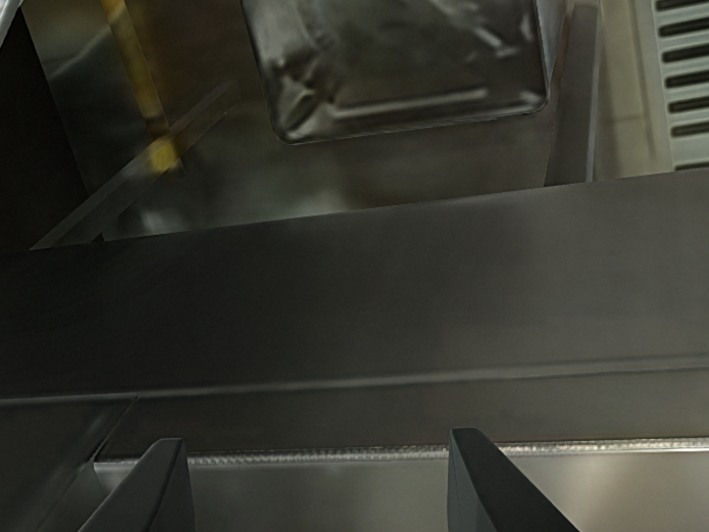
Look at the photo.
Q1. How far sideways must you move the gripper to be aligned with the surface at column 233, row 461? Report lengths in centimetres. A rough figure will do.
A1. left by 3 centimetres

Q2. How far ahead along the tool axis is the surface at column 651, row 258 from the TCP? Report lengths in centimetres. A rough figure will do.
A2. 34 centimetres

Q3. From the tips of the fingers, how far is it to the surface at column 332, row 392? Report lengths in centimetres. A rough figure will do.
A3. 35 centimetres

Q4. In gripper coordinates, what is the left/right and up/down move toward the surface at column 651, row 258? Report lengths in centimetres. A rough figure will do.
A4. right by 18 centimetres, down by 18 centimetres

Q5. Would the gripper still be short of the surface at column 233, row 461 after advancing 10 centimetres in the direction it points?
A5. yes

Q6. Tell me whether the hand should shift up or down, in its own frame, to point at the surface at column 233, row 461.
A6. down

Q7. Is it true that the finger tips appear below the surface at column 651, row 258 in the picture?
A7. yes

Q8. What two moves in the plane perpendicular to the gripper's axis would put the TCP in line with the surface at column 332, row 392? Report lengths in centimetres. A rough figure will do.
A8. right by 2 centimetres, down by 22 centimetres

